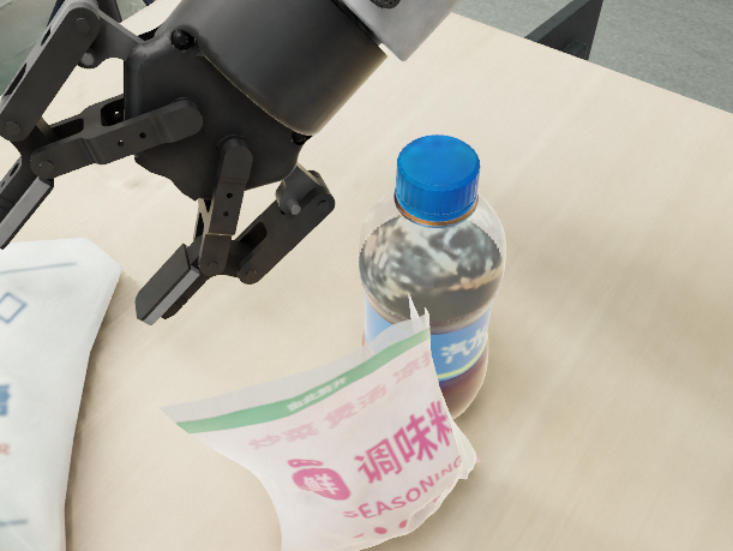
Question: How far from the camera would you say point x=451, y=454 is? Tell me briefly.
Answer: That's 27.5 cm.

Question: If I'm looking through this camera, how far away is point x=61, y=231? Tell me briefly.
Answer: Somewhere near 45.7 cm.

Question: How far away does the small white packet at x=394, y=453 sit from the point where this was shot? Tell me briefly.
Answer: Approximately 26.2 cm.

